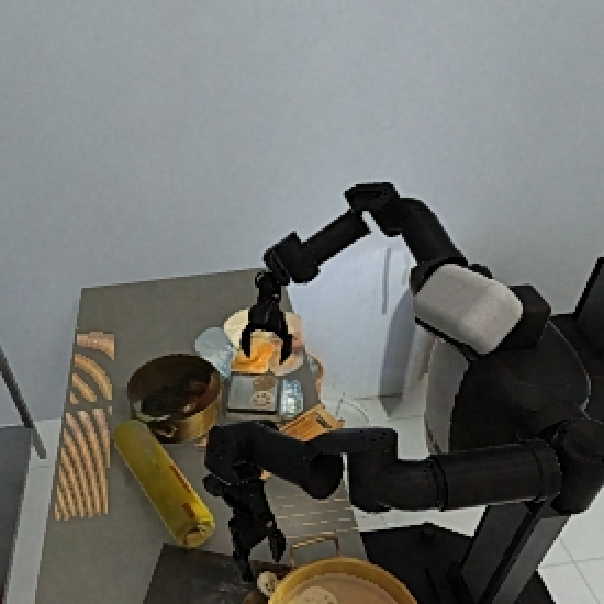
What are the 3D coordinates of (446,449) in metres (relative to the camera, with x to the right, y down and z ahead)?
(0.274, 0.289, 1.124)

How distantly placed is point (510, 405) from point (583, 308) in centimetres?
27.5

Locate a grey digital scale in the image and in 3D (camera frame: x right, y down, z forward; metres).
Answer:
(288, 407), at (-0.043, 0.322, 1.703)

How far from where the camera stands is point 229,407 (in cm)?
167.3

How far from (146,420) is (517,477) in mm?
1044

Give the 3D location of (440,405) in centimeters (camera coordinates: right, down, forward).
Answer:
(25.6, 20.2, 111.6)

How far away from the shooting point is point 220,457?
38.77 inches

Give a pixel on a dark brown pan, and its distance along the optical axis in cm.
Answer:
(168, 385), 172.2 cm

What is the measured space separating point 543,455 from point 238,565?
60.4 centimetres

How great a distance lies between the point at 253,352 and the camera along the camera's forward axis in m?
1.901

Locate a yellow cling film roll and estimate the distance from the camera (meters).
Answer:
(198,519), 1.284 meters

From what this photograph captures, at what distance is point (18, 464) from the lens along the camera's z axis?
84.10 inches

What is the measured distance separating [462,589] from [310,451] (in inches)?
42.46

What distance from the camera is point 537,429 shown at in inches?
36.47

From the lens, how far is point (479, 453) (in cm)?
86.9

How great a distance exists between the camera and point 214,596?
3.979 ft

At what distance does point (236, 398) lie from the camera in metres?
1.704
